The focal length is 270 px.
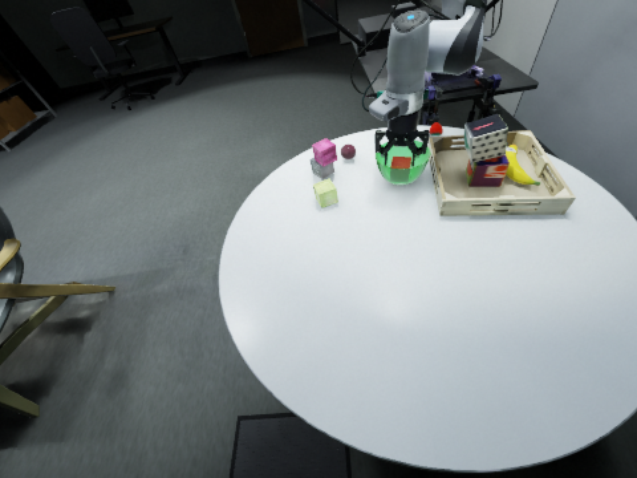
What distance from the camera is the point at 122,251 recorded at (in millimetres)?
1944

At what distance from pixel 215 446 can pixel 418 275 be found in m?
1.084

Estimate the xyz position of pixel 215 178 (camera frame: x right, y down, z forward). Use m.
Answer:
(-0.891, -0.522, 2.371)

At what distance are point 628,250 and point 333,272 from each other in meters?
0.618

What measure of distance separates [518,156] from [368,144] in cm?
46.0

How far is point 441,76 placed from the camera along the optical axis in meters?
1.168

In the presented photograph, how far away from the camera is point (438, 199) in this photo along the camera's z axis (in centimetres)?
72.3

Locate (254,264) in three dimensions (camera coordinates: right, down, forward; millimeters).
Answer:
(-167, 66, 707)

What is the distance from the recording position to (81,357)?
144.6 cm

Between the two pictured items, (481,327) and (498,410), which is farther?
(481,327)

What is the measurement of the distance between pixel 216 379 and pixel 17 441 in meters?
0.903

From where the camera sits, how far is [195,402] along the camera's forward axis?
1208 millimetres

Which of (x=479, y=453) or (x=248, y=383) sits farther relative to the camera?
(x=248, y=383)

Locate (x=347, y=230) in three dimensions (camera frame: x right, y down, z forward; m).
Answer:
(0.075, -0.023, 0.732)

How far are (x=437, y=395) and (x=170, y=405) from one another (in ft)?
4.062

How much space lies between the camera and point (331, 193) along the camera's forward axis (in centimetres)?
77.9

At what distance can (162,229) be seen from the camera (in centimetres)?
203.7

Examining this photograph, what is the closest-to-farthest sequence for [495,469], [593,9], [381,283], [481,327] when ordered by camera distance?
[495,469], [481,327], [381,283], [593,9]

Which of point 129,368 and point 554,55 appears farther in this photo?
point 554,55

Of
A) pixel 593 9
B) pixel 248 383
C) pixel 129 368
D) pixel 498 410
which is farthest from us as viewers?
pixel 593 9

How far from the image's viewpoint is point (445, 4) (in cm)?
98.4

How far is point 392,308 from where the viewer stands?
1.867 ft

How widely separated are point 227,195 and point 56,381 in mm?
1447
